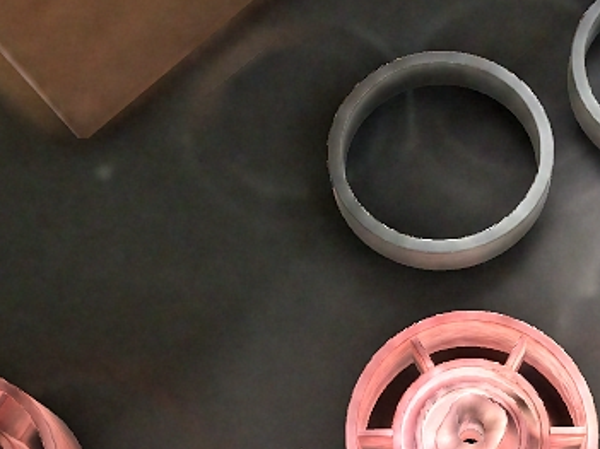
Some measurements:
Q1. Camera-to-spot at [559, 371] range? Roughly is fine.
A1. 25 centimetres.

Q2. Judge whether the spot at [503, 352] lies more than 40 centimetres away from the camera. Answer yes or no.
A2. No.

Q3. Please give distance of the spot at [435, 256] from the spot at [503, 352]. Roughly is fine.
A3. 3 centimetres.

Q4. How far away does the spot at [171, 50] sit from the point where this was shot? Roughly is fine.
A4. 31 centimetres.

